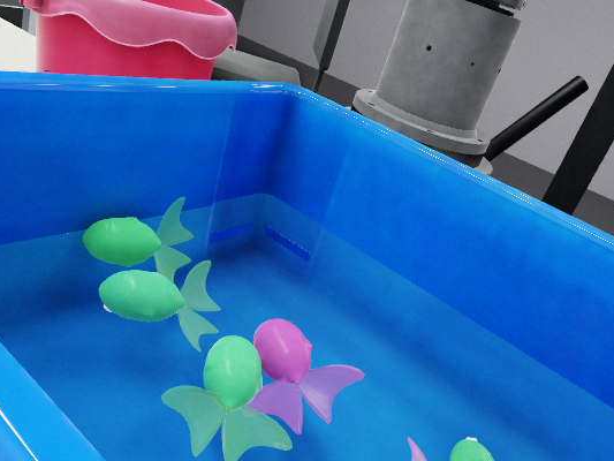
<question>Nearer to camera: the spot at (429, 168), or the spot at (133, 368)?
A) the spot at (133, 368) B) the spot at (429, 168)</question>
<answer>A) the spot at (133, 368)</answer>
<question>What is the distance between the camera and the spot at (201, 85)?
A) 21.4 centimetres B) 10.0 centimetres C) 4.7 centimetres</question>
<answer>A) 21.4 centimetres</answer>
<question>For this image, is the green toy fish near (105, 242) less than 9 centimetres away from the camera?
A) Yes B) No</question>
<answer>B) No</answer>
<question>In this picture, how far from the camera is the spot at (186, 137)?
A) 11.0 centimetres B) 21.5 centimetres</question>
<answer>B) 21.5 centimetres</answer>
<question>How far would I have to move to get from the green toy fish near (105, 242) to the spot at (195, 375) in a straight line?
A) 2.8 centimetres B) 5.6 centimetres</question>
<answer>B) 5.6 centimetres</answer>
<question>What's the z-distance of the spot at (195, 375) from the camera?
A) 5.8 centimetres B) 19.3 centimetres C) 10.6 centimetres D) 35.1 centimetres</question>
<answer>B) 19.3 centimetres</answer>
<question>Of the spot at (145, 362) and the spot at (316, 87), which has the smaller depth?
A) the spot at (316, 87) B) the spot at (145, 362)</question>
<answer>B) the spot at (145, 362)</answer>
